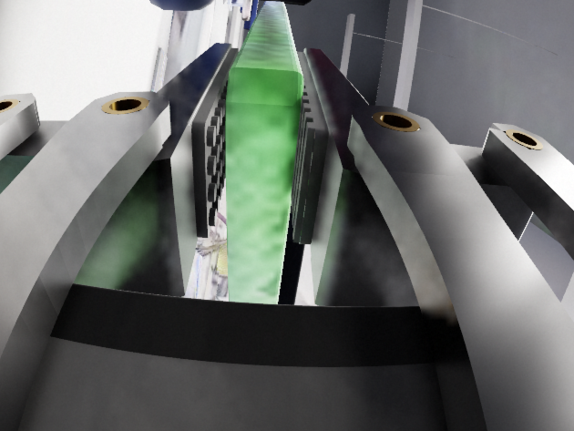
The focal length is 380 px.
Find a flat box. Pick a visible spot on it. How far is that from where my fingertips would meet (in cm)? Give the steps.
Where the fingertips would meet: pixel (265, 89), depth ≈ 10.2 cm
Flat box: pixel (273, 53), depth ≈ 8.0 cm
Ahead = object depth - fingertip depth = 8.0 - 10.2 = -2.2 cm
Right of the fingertips ≈ 0.2 cm
Down from the fingertips ≈ -0.2 cm
Distance = √(ahead² + right² + down²) = √((-2.2)² + 0.2² + (-0.2)²) = 2.2 cm
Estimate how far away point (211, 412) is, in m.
0.02
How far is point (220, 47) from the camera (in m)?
0.09
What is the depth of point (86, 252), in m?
0.03
